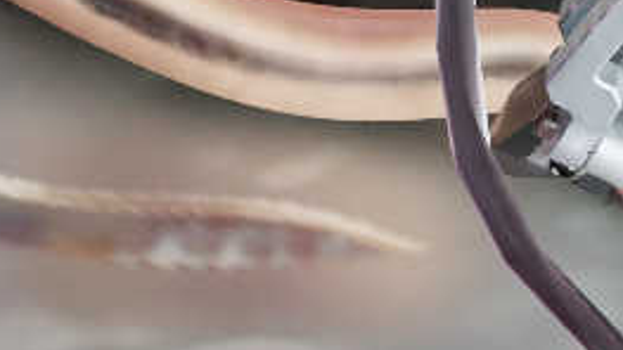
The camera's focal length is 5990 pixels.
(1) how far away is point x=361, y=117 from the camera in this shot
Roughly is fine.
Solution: about 105 cm
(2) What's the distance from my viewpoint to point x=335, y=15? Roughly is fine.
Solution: about 105 cm
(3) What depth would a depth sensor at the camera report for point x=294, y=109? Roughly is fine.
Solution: about 105 cm
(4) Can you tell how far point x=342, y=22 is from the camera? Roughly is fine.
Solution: about 105 cm
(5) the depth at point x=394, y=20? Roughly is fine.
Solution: about 105 cm
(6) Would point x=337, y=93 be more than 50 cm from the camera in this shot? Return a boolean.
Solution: true
